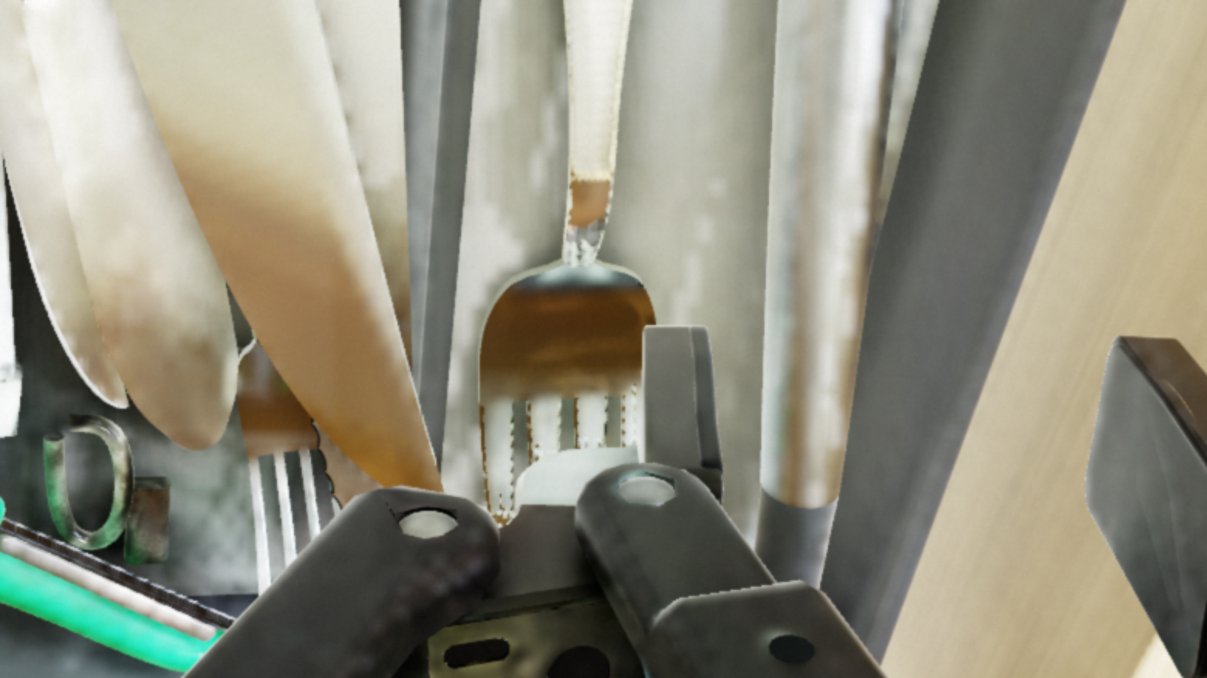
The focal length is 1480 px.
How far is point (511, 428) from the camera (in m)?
0.324
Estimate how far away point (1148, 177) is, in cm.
27.8
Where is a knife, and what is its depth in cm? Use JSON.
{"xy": [296, 223], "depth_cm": 25.7}
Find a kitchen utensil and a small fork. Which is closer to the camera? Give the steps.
Kitchen utensil: at (824, 194), depth ≈ 26.1 cm
Small fork: at (274, 401), depth ≈ 31.1 cm
Comparison: 26.1 < 31.1
Closer to the camera: kitchen utensil
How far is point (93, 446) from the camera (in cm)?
31.4
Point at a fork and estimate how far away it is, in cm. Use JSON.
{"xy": [547, 349], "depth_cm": 31.8}
